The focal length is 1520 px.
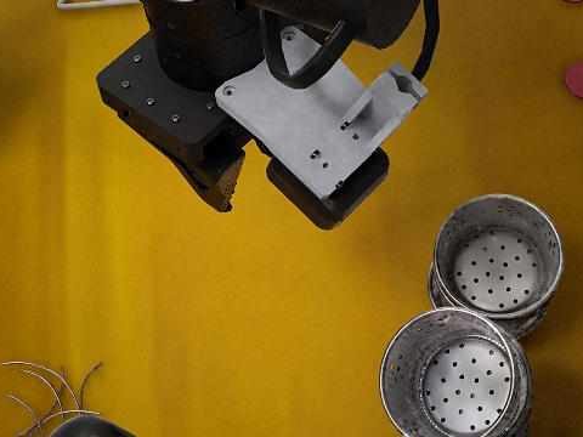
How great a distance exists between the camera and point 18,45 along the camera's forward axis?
1041mm

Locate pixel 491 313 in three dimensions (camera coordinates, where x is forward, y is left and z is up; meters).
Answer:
(0.872, -0.114, -0.055)

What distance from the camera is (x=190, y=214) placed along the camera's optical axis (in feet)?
3.227

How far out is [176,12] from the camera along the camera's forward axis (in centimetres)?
64.0

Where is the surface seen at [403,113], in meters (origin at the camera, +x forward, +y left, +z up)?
(0.642, -0.047, 0.044)

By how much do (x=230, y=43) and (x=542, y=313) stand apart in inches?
13.55

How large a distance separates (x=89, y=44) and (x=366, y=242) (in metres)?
0.240

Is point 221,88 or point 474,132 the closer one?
point 221,88

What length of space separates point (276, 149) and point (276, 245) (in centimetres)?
33.0

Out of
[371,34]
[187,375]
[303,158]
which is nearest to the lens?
[371,34]

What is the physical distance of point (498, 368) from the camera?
81.0 centimetres

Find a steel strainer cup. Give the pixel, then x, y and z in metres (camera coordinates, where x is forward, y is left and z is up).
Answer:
(531, 233), at (0.914, -0.144, -0.009)

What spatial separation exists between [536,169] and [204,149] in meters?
0.375

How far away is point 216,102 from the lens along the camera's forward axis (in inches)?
26.52

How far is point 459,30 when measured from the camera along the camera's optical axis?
1061 millimetres

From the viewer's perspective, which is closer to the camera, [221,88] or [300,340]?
[221,88]

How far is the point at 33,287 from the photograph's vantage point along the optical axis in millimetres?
954

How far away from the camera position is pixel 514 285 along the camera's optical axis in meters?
0.909
